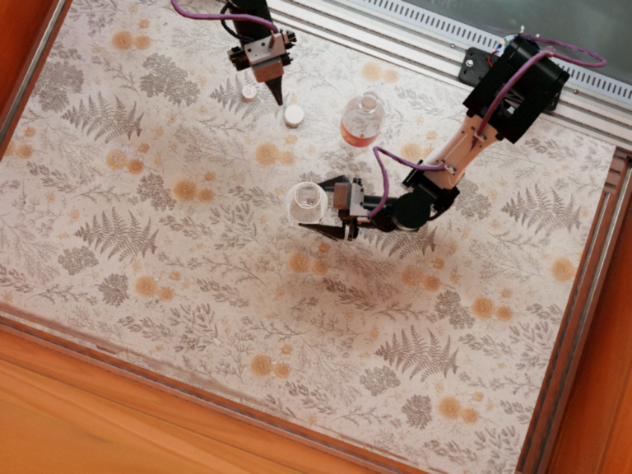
### Work out how far the clear bottle located at (306,208) is from the camera's viewpoint. Answer in m. Roughly is fine. Reply in plain English.
Looks like 0.93 metres.

### From the camera's point of view, which is nearer: pixel (264,48) or pixel (296,116)? Reply in plain English.
Pretty sure it's pixel (264,48).

### How much distance separates the camera from pixel (527,439), in m? Roughly is fine. Reply in plain English.
Its depth is about 1.13 metres.

### What distance separates pixel (336,25) from the camera, in m? Roughly is fine. Reply in plain English.
Roughly 1.20 metres.

### Please report the distance between the lens and pixel (431,174). Answer in m. Roughly is fine. Reply in plain English.
Depth: 0.98 metres.

